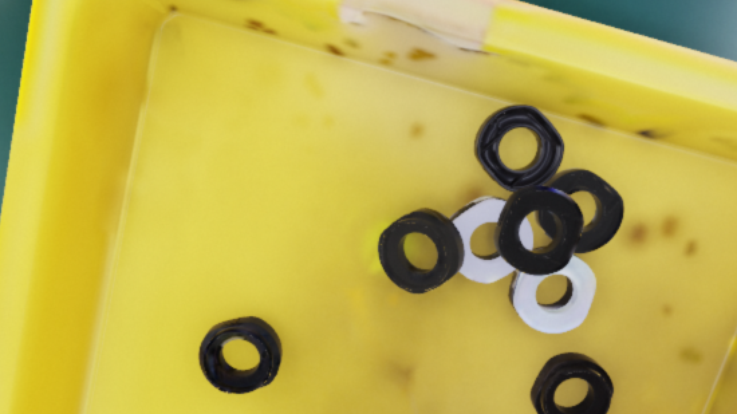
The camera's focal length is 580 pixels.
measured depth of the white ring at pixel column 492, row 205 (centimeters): 18.2
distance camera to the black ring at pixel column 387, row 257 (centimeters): 18.8
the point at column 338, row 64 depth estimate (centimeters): 18.4
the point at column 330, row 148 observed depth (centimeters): 18.8
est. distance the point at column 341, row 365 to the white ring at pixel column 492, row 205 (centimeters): 7.7
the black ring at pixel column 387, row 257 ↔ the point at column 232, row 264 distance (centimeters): 5.3
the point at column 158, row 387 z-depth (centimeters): 20.3
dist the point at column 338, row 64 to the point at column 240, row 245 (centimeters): 6.7
